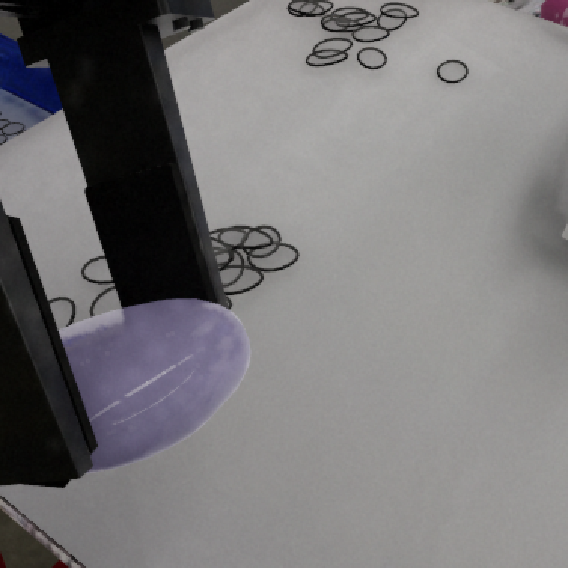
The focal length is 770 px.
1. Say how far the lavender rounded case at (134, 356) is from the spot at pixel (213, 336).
2 cm
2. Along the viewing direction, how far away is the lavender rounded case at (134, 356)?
13 cm
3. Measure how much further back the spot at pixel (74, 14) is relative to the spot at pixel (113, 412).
5 cm
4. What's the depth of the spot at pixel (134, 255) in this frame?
17 cm
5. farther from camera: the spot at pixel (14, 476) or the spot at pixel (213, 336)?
the spot at pixel (213, 336)
